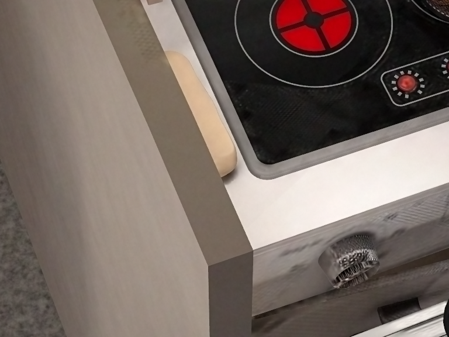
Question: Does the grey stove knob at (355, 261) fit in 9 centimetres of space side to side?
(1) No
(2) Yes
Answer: (2) Yes

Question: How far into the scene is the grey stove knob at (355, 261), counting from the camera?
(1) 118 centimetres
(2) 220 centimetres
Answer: (1) 118 centimetres

